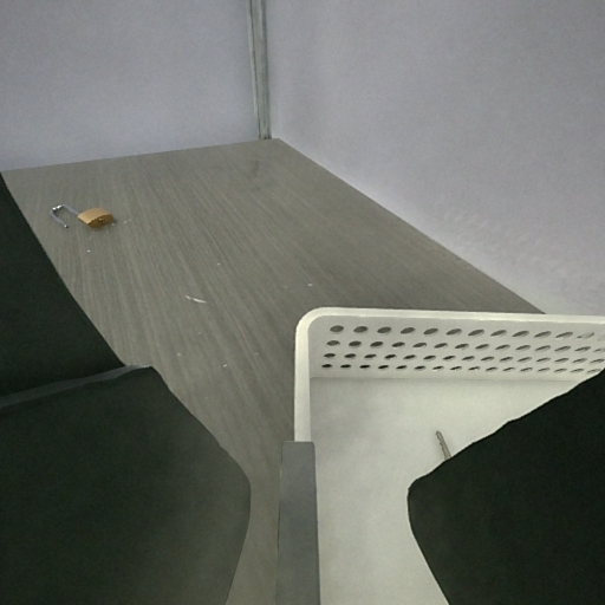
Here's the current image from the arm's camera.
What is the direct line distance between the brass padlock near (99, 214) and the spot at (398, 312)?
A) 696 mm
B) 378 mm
B
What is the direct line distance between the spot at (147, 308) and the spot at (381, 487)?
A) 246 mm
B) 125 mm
A
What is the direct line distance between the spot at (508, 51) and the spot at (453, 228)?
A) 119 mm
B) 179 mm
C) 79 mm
B
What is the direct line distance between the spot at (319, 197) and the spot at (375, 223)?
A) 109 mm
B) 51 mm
A
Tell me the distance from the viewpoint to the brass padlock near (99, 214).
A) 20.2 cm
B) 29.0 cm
B
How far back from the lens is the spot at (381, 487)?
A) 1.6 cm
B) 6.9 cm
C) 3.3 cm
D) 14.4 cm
D
